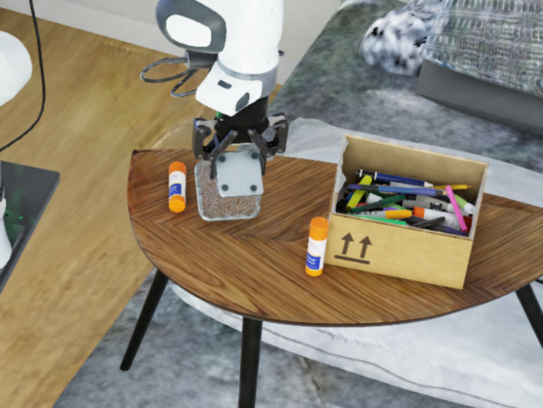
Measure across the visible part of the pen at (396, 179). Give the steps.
Actual size ≈ 12.6 cm
Edge pixels: (356, 172), (433, 186)
Size in pixels = √((433 − 356)² + (186 − 172)²) = 78 px
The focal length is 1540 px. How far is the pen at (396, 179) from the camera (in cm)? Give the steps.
Distance from the camera = focal length × actual size ÷ size in pixels = 1540 × 12.6 ÷ 78 = 248.8 cm
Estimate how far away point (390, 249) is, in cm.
233.5
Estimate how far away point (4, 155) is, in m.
4.17
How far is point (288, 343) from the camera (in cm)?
284.1
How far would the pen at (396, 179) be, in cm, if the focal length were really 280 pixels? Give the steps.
Distance from the camera = focal length × actual size ÷ size in pixels = 280 × 12.6 ÷ 78 = 45.2 cm
